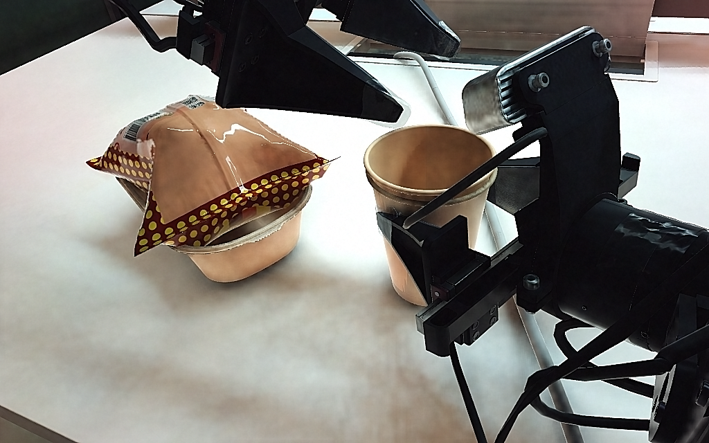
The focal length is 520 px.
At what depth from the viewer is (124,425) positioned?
30.1 centimetres

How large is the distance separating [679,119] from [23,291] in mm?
597

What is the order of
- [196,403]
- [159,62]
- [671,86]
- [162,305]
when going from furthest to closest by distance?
[159,62]
[671,86]
[162,305]
[196,403]

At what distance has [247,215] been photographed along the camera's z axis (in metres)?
0.375

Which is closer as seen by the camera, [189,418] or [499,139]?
[189,418]

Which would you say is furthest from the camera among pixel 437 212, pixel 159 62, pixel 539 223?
pixel 159 62

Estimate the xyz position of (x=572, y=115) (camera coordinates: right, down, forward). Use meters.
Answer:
(0.089, -0.043, 0.213)

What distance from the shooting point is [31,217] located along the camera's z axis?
1.587 feet

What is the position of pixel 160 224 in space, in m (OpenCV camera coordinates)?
(-0.123, 0.002, 0.329)

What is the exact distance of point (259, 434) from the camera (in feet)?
0.943

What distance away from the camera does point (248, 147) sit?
0.357 meters

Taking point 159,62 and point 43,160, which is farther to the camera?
point 159,62

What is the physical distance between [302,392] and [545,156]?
0.191m

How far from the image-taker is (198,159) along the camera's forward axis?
34.3 cm

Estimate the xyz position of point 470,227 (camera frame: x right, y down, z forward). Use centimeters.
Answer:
(6.8, 0.3, 30.4)

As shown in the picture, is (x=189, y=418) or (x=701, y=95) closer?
(x=189, y=418)

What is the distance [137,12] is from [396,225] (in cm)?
18.1

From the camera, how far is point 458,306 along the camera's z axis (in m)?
0.228

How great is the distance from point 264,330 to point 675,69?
0.541 metres

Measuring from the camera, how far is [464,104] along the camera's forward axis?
0.712 feet

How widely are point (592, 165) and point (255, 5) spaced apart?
15.8 centimetres

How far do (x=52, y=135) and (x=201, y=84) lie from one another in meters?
0.191

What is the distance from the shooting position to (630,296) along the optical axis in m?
0.211
